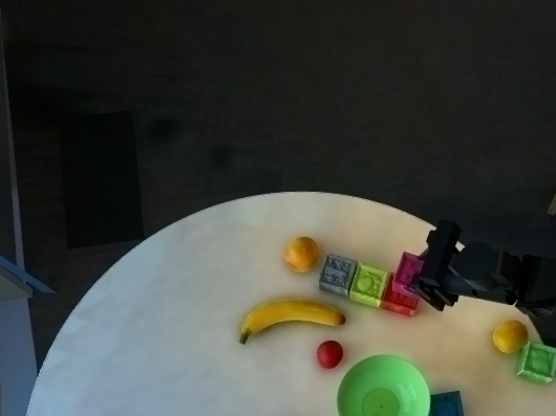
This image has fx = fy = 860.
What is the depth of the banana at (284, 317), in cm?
146.1
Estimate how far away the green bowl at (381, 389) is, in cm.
142.1
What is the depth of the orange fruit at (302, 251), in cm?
147.4
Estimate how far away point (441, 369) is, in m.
1.50
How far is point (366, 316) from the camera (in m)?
1.51
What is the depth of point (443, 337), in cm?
151.3
